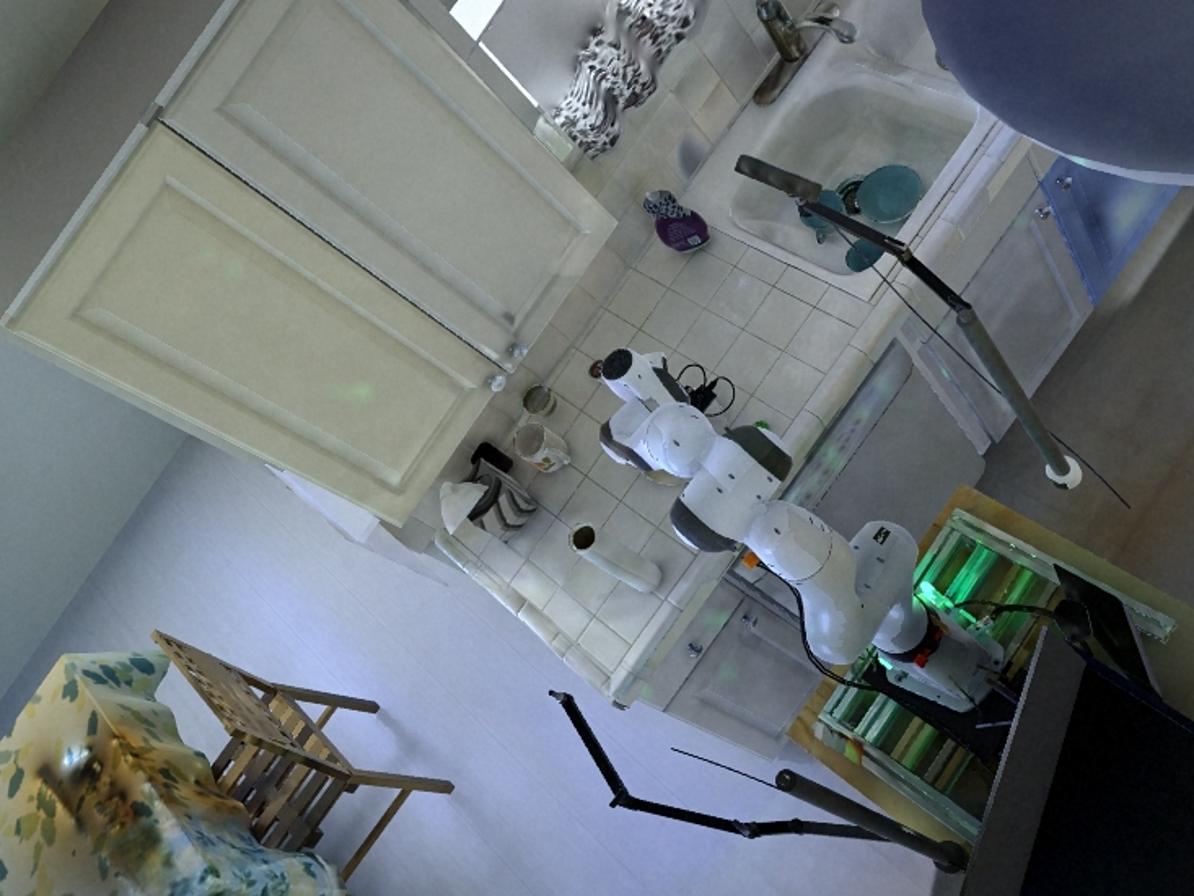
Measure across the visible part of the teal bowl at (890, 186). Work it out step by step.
True span ~ 13.8 cm
Opposite edges: (857, 193), (921, 193)
Span in the image = 921 - 857 = 64 px
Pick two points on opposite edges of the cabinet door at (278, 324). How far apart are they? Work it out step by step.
True span ~ 34.7 cm
Opposite edges: (205, 429), (332, 247)
Span in the image = sqrt((332 - 205)**2 + (429 - 247)**2) = 222 px
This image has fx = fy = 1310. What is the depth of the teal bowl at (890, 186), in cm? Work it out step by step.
Depth = focal length * true span / span in the image = 1310 * 13.8 / 64 = 282.5 cm
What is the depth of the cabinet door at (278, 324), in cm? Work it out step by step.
Depth = focal length * true span / span in the image = 1310 * 34.7 / 222 = 204.8 cm
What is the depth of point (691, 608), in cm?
262.0
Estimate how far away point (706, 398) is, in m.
2.50
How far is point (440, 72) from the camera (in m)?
2.04
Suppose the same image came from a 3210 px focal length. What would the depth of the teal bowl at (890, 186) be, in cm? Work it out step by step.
Depth = focal length * true span / span in the image = 3210 * 13.8 / 64 = 692.2 cm
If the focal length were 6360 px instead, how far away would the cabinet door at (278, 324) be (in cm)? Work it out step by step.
Depth = focal length * true span / span in the image = 6360 * 34.7 / 222 = 994.1 cm
